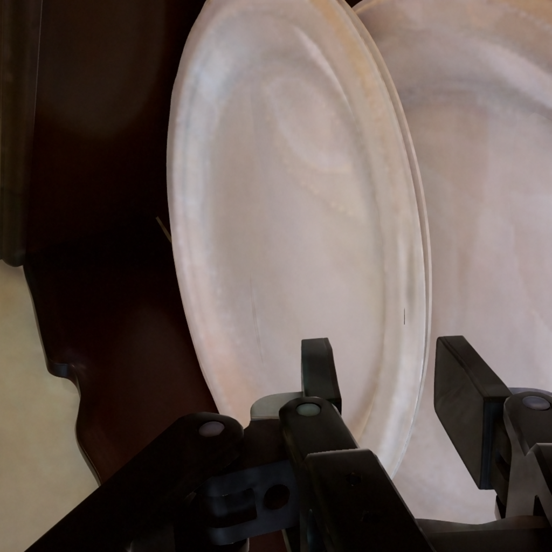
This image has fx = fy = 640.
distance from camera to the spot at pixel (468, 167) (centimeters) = 25.2
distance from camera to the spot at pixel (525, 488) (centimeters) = 10.6
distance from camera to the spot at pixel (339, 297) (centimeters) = 27.6
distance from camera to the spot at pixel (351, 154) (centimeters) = 25.4
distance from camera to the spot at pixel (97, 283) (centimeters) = 44.9
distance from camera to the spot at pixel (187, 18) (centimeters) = 36.6
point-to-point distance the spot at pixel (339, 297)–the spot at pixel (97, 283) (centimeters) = 23.0
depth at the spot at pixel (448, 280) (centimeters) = 27.2
